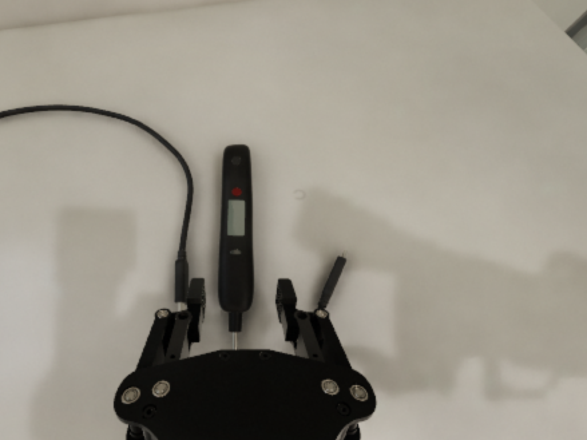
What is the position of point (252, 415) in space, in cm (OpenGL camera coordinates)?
(-1.5, -6.4, -8.3)

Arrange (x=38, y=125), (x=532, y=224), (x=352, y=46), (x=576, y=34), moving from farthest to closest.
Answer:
(x=576, y=34), (x=352, y=46), (x=532, y=224), (x=38, y=125)

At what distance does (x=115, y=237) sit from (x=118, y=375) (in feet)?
0.309

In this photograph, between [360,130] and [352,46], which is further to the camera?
[352,46]

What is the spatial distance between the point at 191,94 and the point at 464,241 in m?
0.264

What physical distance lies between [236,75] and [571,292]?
0.328m

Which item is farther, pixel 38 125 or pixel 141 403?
pixel 38 125

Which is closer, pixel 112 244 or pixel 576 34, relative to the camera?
pixel 112 244

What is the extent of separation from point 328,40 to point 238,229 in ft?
0.816

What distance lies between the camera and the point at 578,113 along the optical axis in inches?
13.71

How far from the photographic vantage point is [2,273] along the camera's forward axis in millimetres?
152

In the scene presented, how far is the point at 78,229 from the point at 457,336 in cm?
28.1

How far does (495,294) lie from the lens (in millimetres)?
233

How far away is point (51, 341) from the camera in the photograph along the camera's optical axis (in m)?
0.143

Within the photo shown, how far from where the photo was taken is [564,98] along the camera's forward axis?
35.5 centimetres

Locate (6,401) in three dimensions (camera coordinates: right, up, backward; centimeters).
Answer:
(-17.1, -10.8, -12.4)

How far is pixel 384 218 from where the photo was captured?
24.2cm

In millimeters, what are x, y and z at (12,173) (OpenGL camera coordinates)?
(-224, 37, -184)

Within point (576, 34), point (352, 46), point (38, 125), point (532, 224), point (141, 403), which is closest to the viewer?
point (141, 403)

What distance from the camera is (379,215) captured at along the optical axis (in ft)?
0.794

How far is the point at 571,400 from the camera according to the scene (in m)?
0.210

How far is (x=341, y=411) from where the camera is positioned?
9.2cm

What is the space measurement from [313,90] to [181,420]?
0.287 meters
